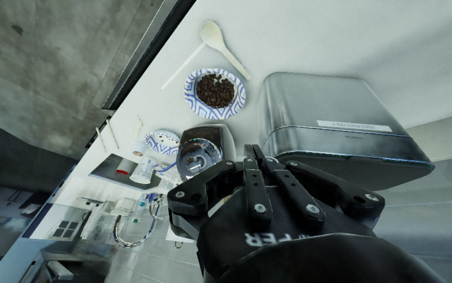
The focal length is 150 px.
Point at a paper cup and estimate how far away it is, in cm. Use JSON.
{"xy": [139, 176], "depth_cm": 64.5}
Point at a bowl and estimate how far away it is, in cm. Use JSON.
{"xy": [158, 144], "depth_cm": 60.2}
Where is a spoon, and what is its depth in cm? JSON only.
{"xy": [207, 35], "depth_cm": 28.5}
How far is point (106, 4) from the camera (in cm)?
94.1
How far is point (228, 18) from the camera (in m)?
0.265
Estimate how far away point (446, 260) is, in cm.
31.3
